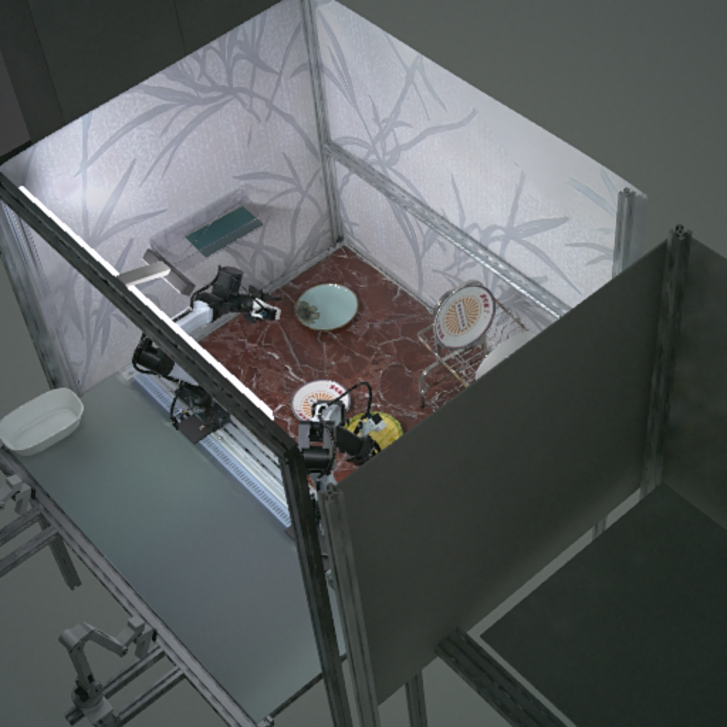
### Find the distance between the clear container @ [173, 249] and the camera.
About 4.19 meters

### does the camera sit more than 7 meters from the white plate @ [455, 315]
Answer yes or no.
No

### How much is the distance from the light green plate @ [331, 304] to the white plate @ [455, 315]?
About 0.67 meters

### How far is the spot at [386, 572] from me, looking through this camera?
About 3.23 meters

